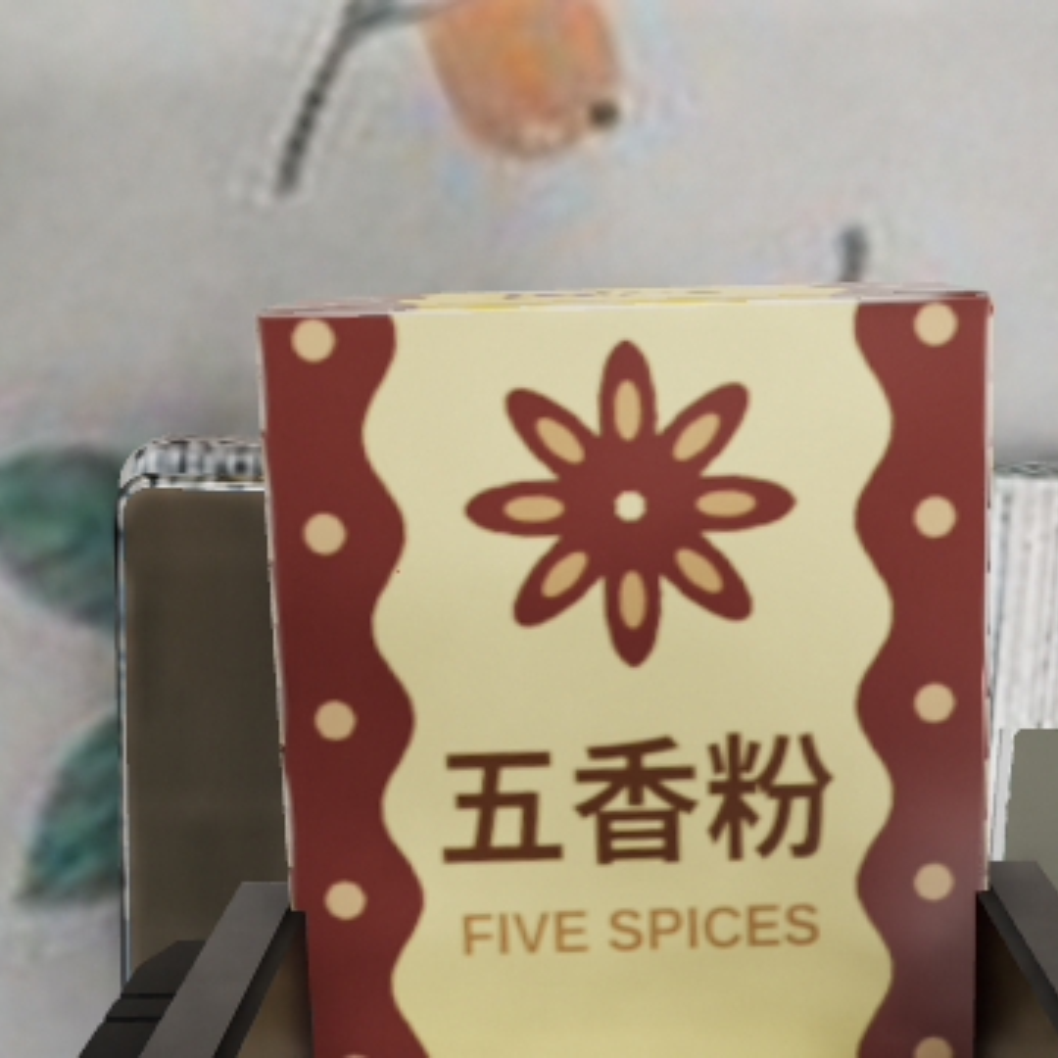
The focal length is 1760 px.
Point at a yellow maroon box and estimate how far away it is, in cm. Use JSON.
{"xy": [556, 512], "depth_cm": 13.8}
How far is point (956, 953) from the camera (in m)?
0.145
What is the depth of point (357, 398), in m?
0.136
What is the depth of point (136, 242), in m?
0.207
